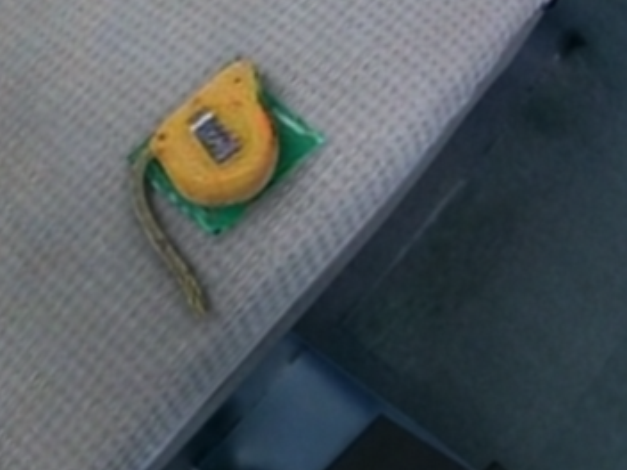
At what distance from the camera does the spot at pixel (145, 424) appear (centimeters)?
36.4 centimeters
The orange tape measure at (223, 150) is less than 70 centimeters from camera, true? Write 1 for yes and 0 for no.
1
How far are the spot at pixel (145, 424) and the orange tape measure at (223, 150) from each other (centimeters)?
17.2 centimeters
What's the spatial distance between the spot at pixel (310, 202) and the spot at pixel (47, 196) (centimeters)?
17.4 centimeters
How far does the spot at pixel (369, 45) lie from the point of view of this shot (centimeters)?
41.6 centimeters
